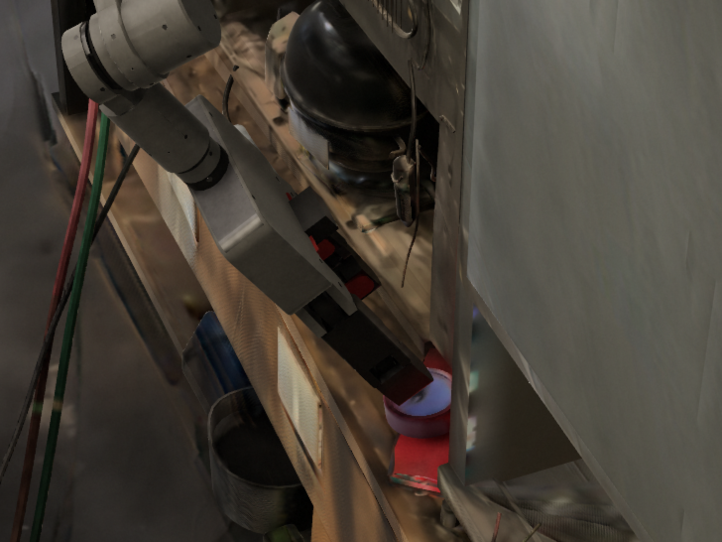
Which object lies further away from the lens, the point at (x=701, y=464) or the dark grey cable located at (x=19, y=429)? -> That's the dark grey cable located at (x=19, y=429).
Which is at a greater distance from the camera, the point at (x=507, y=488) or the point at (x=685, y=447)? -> It would be the point at (x=507, y=488).
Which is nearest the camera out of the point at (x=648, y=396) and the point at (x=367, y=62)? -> The point at (x=648, y=396) is closer.
